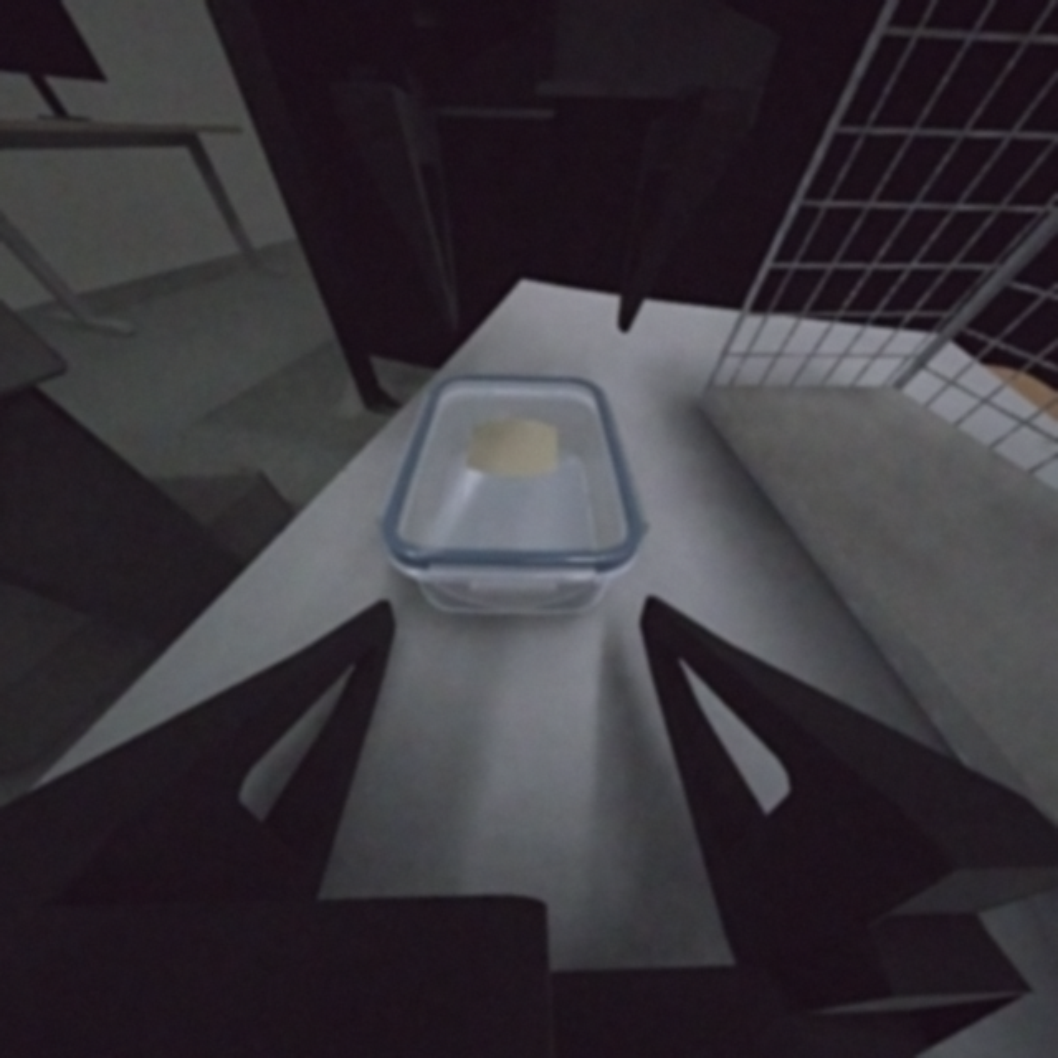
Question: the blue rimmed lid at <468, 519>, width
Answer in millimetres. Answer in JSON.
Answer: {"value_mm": 90}

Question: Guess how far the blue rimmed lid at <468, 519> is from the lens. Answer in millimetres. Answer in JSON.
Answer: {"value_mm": 107}

